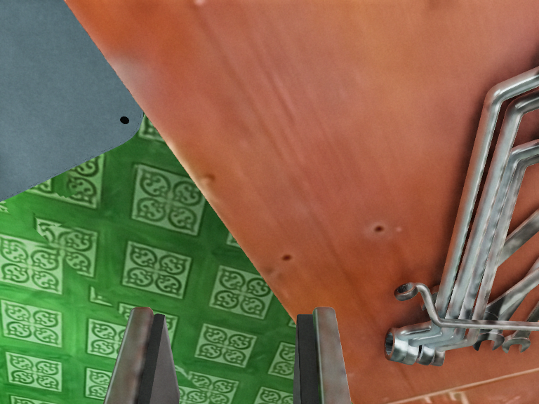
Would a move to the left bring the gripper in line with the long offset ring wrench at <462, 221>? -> no
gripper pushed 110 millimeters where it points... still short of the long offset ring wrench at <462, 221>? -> yes
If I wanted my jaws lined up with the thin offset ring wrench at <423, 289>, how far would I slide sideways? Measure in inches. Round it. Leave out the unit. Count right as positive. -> +4
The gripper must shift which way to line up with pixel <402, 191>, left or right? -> right
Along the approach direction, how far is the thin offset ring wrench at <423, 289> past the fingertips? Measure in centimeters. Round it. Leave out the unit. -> 18
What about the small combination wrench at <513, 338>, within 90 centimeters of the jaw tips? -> yes
